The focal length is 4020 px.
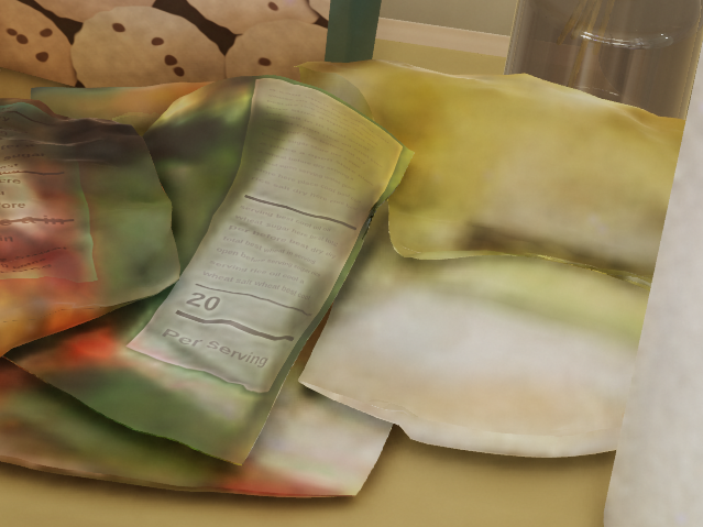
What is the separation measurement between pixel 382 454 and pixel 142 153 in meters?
0.160

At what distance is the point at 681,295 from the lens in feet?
4.656

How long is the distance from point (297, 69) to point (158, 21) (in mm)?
61

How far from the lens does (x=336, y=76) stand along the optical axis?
5.332 ft

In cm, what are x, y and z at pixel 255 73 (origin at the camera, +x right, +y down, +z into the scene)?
(-4.0, -7.9, 167.5)

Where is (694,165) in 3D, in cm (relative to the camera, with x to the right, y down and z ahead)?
(11.9, -3.4, 139.7)

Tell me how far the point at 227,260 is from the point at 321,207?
45 millimetres

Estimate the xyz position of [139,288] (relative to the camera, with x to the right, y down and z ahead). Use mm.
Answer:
(-81, 10, 1535)

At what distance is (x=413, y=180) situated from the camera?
5.234 ft

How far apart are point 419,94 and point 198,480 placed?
0.216 metres

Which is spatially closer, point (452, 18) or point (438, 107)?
point (438, 107)

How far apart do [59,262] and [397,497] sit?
0.156 m

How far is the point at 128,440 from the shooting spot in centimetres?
150.1

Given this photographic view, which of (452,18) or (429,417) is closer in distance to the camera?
(429,417)

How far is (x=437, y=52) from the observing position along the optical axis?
5.775 ft

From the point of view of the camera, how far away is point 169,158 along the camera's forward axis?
1.597m

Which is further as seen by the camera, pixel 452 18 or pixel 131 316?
pixel 452 18

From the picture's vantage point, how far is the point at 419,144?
1.604 metres

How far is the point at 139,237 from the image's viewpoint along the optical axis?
1.548 meters

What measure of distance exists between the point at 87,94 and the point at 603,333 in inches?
9.95

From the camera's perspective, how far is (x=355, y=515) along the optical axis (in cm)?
149.7
